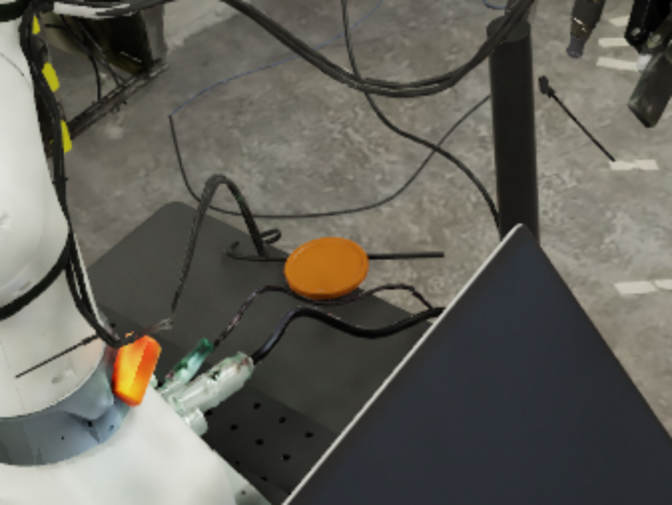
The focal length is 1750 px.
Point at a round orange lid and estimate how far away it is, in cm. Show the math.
Location: (324, 276)
Edge pixels: (285, 268), (368, 268)
Size in pixels = 368 − 285 = 83 px
True size ≈ 6.8 cm
Depth = focal length × true size ÷ size in pixels = 1750 × 6.8 ÷ 83 = 143.4 cm
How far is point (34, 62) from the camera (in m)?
1.02
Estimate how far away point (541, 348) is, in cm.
94.2
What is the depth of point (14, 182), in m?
0.91
